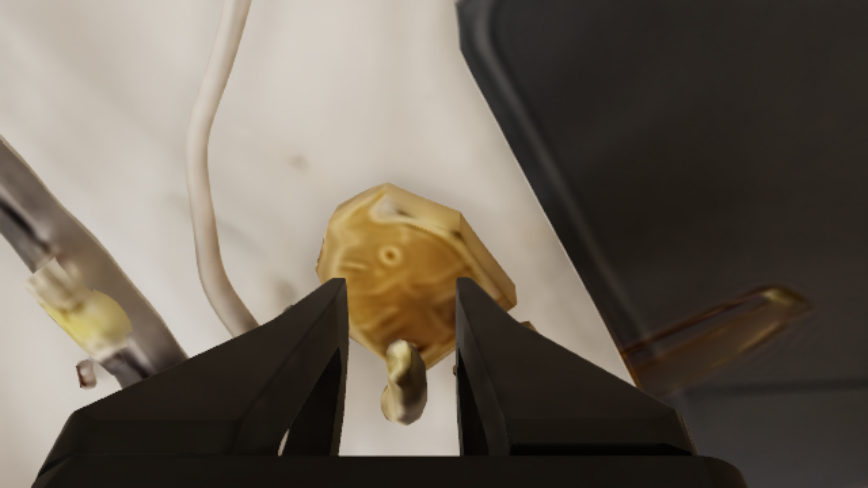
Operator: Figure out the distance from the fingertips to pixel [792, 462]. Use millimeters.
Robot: About 108 mm.
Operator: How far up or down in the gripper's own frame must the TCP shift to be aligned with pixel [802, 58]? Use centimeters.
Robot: 4.5 cm up.
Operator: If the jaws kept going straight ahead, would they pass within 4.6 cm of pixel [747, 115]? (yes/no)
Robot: No.
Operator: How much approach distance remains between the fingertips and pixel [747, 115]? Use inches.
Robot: About 0.5 in.
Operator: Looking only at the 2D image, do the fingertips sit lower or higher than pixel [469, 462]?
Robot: Higher.
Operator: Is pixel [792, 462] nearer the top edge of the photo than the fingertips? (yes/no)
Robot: No.
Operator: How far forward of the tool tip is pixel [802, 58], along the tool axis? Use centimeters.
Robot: About 1.2 cm.
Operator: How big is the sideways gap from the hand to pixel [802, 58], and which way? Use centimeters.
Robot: 7.2 cm right.
